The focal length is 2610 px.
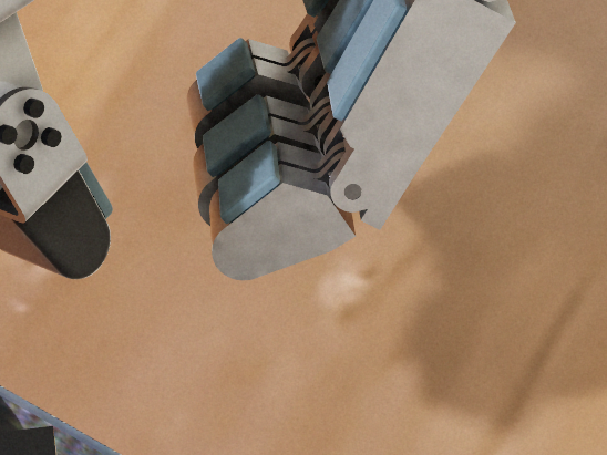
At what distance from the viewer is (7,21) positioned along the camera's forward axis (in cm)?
51.8

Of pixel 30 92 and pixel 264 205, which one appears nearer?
pixel 30 92

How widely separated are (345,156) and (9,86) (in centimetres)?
9.4

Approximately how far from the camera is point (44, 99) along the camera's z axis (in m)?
0.525

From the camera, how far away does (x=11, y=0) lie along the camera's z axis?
0.509 m

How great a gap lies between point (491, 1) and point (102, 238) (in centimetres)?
10.1

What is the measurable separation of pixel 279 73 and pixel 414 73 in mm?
77

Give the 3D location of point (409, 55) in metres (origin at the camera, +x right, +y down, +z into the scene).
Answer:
(0.023, -0.038, 0.572)

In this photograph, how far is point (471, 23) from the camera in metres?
0.569

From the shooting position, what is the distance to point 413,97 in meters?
0.576

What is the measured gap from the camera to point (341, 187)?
584 millimetres

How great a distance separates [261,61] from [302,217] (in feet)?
0.239

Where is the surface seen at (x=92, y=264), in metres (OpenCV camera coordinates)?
(-0.045, 0.008, 0.552)

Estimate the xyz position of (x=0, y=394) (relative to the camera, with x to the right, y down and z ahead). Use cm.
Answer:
(-6.4, 3.6, 55.5)

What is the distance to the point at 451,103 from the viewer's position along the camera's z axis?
577mm

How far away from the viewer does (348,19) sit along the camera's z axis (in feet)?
1.997

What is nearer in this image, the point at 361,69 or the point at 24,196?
the point at 24,196

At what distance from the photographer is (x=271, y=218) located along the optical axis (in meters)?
0.587

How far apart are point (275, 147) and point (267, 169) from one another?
1.4cm
